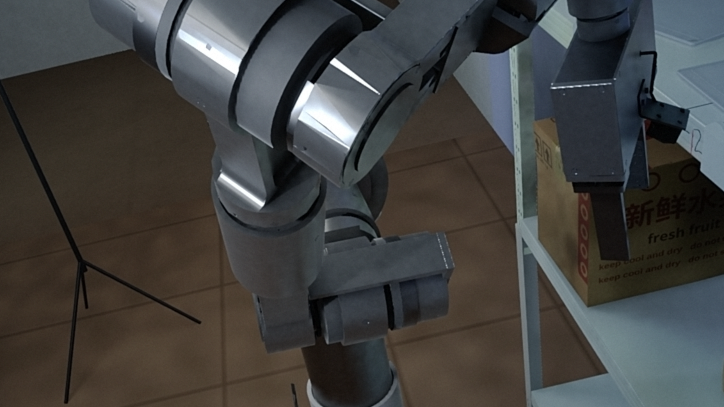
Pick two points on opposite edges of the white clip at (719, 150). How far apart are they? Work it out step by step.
Actual span ≈ 7.9 cm
Endpoints: (716, 184), (722, 120)
Span in pixels = √((722 - 716)² + (184 - 120)²) = 64 px
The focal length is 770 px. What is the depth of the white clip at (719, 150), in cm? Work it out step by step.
Distance from the camera = focal length × actual span / span in pixels = 770 × 7.9 / 64 = 95.0 cm
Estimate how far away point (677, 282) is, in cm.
159.2
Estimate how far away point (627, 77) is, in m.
0.560
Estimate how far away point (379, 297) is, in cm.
68.2
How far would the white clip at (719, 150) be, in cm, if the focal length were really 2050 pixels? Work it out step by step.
Distance from the camera = focal length × actual span / span in pixels = 2050 × 7.9 / 64 = 253.0 cm
